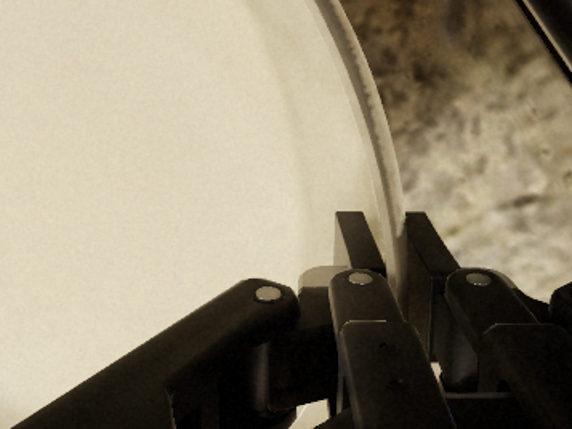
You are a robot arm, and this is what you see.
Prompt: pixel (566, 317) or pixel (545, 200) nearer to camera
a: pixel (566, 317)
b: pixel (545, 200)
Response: a

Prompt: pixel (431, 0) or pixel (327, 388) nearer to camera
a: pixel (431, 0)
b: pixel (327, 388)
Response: b

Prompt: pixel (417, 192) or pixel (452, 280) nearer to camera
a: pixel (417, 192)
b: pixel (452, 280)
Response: b

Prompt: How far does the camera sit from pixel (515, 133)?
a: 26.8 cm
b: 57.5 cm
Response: a

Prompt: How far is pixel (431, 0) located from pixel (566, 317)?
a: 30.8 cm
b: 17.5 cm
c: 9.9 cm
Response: b

